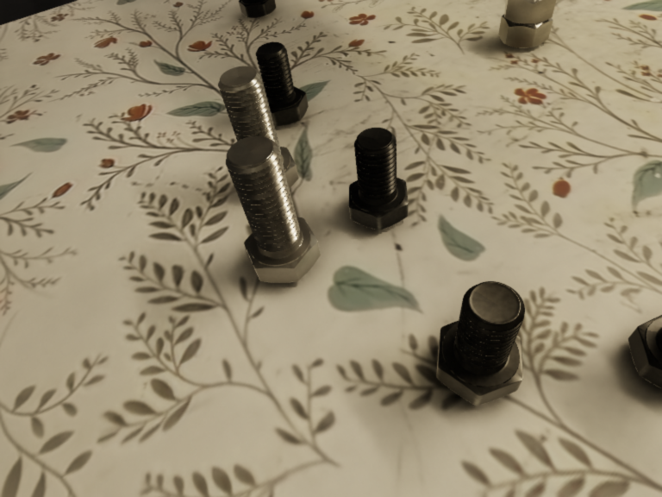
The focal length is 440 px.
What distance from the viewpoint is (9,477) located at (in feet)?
0.409

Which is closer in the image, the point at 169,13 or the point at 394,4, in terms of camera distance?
the point at 394,4

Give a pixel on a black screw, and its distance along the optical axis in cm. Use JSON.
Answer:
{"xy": [382, 204], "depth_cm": 16.2}

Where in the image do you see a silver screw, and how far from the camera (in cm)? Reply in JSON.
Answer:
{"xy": [277, 225], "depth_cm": 14.1}

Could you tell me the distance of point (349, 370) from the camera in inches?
5.26

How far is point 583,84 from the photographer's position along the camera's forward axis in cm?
21.3

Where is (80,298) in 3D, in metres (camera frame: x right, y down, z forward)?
(-0.092, 0.018, 0.164)

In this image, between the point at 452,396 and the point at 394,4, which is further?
the point at 394,4

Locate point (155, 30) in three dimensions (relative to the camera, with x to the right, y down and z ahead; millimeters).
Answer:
(-123, -153, 312)

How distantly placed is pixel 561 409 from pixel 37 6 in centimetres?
51.1

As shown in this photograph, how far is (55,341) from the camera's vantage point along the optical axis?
153 mm

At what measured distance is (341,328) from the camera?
5.64 inches

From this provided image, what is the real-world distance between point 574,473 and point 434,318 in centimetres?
5.3

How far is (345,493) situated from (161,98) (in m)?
0.224

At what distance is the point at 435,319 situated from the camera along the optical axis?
141 mm

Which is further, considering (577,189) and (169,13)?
(169,13)

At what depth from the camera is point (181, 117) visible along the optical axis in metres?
0.235

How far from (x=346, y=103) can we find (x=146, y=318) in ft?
0.464

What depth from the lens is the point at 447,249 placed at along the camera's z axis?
15.9cm
